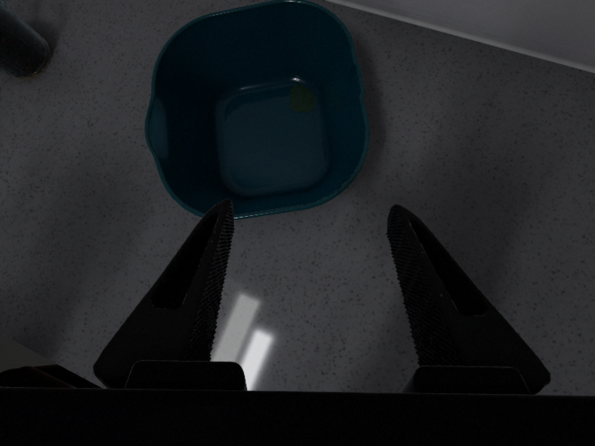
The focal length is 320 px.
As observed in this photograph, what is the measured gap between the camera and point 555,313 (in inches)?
13.26

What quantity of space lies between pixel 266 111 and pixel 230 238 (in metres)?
0.315

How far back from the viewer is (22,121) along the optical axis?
17.28 inches

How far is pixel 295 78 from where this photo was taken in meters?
0.399

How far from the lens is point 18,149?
1.422 ft

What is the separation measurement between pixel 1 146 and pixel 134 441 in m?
0.562

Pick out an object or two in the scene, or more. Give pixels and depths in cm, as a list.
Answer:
- teal container (270, 133): 39.6 cm

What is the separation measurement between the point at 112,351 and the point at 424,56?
17.48 inches

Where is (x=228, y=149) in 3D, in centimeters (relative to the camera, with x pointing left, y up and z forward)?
(8.7, 9.2, 39.8)

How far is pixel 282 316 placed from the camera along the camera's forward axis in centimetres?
36.6

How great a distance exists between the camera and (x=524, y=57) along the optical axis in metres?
0.378

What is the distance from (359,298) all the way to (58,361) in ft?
1.222

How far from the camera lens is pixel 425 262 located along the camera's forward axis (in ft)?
0.317

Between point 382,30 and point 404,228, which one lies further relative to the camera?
point 382,30

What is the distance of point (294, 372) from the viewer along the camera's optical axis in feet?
1.168

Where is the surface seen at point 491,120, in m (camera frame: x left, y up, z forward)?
(-0.228, 0.121, 0.372)

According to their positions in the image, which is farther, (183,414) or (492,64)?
(492,64)

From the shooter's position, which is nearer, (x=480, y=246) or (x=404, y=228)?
(x=404, y=228)
